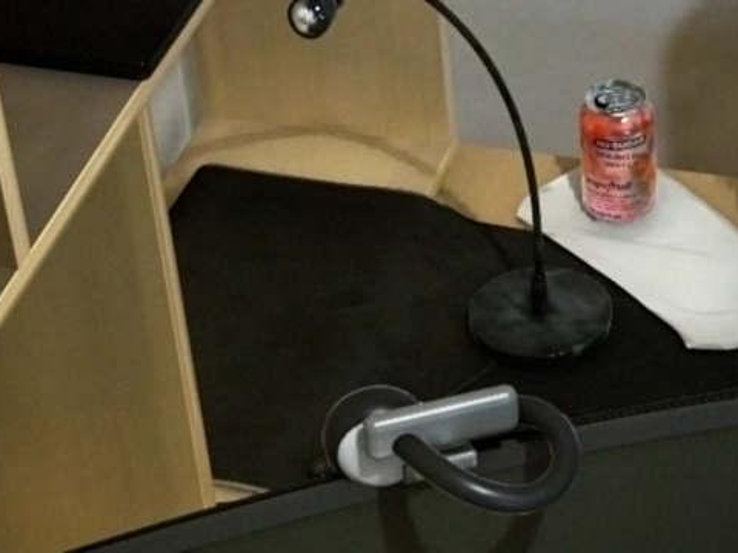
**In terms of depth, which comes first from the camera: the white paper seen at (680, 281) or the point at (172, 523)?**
The point at (172, 523), it seems.

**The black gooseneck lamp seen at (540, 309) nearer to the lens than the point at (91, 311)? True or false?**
False.

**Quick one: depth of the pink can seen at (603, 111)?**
Roughly 2.8m.

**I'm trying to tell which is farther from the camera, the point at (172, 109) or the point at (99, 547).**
The point at (172, 109), I'd say.

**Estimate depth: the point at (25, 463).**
The depth is 2.4m.

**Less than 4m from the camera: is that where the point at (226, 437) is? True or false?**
True.

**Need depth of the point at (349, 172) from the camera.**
Around 2.9m.

